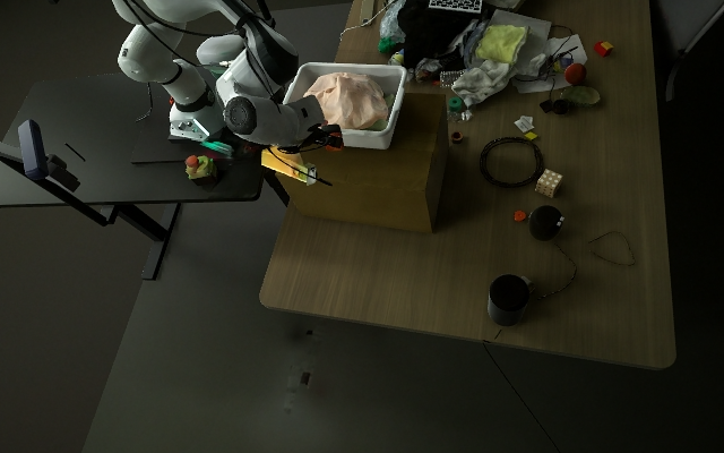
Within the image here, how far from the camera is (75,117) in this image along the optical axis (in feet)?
6.003

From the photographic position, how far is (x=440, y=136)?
4.657 feet

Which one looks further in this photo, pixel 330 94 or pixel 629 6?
pixel 629 6

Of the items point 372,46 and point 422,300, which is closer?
point 422,300

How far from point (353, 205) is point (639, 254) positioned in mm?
855

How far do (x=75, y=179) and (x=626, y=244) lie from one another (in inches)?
59.04

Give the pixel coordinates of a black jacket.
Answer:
[423,41]

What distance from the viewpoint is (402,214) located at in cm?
142.7

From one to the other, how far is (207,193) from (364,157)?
21.30 inches

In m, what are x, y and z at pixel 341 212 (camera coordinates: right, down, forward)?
(-0.070, -0.047, 1.528)

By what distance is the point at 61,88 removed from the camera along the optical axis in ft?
6.354

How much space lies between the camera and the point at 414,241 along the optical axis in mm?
1492

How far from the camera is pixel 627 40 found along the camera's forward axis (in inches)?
66.50

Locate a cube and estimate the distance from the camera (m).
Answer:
(551,185), 1.422 m

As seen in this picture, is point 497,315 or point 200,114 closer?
point 497,315

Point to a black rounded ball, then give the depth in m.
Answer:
(550, 221), 1.320 m

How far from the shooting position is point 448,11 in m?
1.772

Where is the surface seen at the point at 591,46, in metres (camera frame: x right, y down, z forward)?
(0.856, -0.670, 1.710)

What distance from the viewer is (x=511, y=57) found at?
1689 mm

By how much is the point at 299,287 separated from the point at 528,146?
91.2 cm
